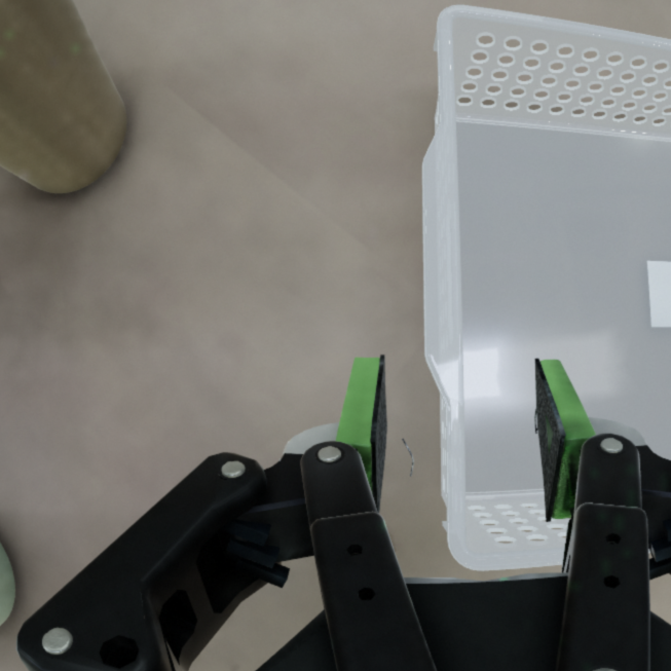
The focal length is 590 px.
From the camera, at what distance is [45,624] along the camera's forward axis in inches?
3.01

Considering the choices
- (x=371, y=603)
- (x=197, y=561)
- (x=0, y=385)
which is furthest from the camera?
(x=0, y=385)

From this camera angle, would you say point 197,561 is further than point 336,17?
No

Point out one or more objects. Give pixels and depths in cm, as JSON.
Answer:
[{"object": "white plastic basket", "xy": [553, 215], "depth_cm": 27.3}]

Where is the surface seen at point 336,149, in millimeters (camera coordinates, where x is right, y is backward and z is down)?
(-1, -280, -90)

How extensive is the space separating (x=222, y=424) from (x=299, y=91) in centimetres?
16.7

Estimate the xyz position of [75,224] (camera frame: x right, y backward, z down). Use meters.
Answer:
(-0.133, -0.279, -0.052)

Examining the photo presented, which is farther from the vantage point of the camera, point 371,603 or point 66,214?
point 66,214

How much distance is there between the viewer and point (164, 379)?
0.27 meters

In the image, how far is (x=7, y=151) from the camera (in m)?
0.21

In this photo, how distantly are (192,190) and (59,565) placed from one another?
0.649 ft

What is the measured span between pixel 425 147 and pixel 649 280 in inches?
5.22

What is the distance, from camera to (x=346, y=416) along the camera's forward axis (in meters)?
0.13

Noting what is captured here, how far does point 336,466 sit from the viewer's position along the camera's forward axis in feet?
0.36

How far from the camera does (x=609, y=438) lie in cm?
10.7

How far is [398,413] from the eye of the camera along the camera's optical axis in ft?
0.88

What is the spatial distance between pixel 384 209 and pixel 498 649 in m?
0.23

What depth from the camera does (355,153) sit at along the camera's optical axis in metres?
0.28
